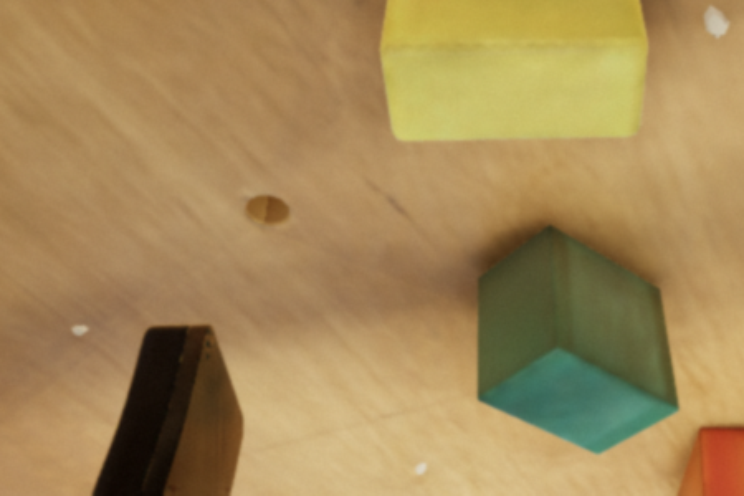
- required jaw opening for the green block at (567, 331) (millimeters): 48
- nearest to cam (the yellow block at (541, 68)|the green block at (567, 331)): yellow block
